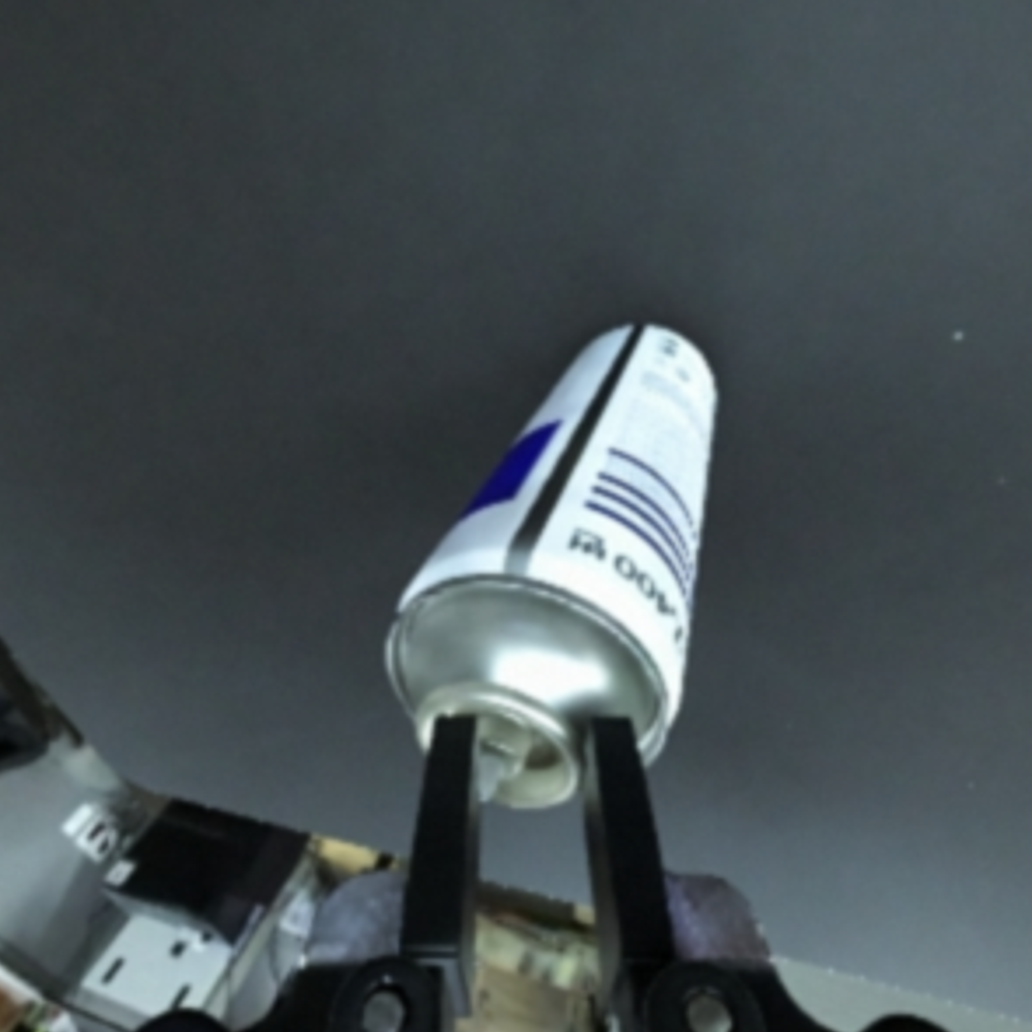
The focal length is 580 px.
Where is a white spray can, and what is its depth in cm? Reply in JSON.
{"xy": [596, 578], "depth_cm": 10.0}
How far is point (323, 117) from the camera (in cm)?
21.3
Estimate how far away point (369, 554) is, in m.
0.339
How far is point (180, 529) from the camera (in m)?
0.377
